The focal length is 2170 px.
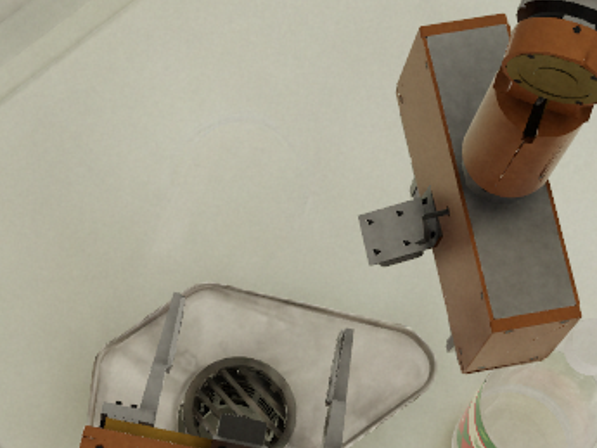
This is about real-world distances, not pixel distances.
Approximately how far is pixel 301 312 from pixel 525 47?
0.51m

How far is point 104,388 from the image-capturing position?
1352mm

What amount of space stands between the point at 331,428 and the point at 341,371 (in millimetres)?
32

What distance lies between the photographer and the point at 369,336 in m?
1.38

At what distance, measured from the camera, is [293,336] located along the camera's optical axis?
137.2cm

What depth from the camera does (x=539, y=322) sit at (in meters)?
1.01

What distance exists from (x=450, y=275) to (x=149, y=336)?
0.34 m

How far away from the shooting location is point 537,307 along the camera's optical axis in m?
1.01

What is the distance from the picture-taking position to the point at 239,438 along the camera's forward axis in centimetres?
106.2

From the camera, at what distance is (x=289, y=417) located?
4.329ft

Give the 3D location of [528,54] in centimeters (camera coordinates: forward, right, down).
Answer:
(89.2, 9.4, -6.9)

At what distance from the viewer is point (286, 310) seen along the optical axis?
4.522 ft

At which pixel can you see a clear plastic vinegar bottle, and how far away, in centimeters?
(511,433), 130.1 centimeters

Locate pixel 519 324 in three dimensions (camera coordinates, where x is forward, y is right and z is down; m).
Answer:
(1.011, 0.103, 0.047)
